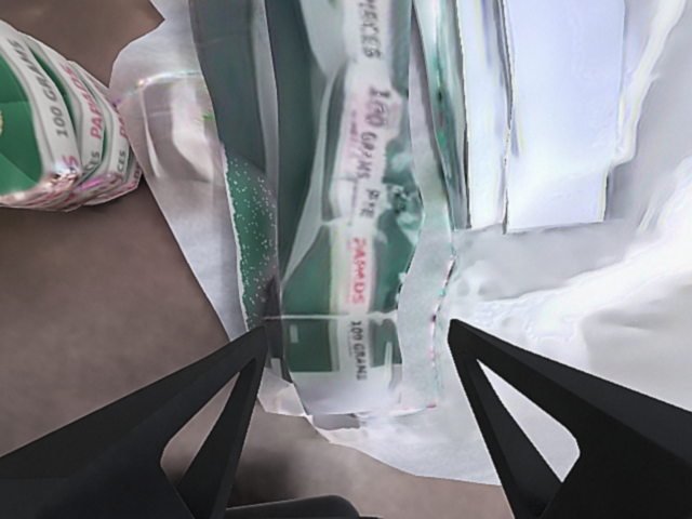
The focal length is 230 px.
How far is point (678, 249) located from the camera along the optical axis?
191 mm

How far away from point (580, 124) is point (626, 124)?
32 millimetres

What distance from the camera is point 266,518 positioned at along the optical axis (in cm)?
15.4

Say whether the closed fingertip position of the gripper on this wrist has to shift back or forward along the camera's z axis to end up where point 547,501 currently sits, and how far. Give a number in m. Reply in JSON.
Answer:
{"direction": "back", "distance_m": 0.044}

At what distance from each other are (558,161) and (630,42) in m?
0.083

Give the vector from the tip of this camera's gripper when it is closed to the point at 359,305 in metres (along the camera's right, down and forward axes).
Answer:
(0.003, -0.008, 0.027)

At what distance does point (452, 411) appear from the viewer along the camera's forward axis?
0.210 m

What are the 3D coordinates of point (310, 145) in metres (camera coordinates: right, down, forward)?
(-0.018, -0.058, 0.116)

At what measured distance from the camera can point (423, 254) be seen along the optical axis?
0.190 meters

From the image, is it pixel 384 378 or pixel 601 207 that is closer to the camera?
pixel 384 378

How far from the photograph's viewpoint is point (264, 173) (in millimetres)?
149

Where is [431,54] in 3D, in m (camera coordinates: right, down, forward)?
(0.061, -0.146, 0.164)

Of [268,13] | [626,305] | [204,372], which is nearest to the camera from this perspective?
[204,372]

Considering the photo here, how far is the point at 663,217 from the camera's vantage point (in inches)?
7.20

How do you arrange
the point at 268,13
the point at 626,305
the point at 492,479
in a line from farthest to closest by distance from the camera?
the point at 492,479 → the point at 626,305 → the point at 268,13

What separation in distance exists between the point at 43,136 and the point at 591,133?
338 mm

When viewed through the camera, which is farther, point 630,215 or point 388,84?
point 630,215

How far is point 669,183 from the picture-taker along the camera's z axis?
17.8 cm

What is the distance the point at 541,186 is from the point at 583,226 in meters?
0.046

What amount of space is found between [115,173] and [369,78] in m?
0.168

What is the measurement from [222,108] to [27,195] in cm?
10.9

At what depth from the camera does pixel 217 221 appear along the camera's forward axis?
0.560 feet

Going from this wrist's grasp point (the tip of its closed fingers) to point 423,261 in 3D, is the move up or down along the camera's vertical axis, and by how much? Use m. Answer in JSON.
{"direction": "up", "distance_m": 0.034}

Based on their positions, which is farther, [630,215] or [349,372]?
[630,215]

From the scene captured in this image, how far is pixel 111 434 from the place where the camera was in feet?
0.148

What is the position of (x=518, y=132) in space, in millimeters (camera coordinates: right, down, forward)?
(130, -96, 174)

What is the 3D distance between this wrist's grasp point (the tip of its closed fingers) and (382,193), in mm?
76
